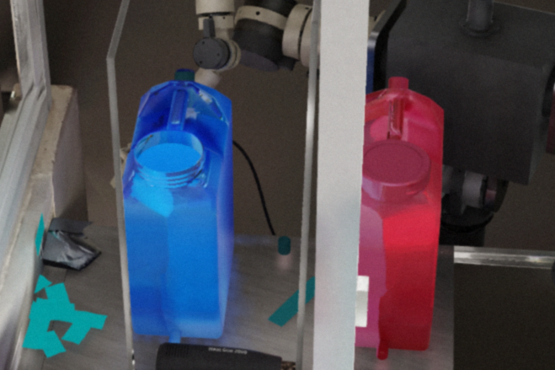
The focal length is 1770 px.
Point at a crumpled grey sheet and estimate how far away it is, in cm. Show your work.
Position in the image: (68, 241)
Opposite edges: (45, 240), (99, 248)
Size in pixels = √((99 - 45)² + (248 - 240)²) = 55 px
True size ≈ 10.4 cm
Depth = focal length · true size / size in pixels = 1770 · 10.4 / 55 = 334.7 cm
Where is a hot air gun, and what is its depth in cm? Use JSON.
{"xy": [201, 368], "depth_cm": 301.5}
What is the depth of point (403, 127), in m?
2.98
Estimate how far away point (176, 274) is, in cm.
299.2
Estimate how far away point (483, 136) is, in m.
3.24
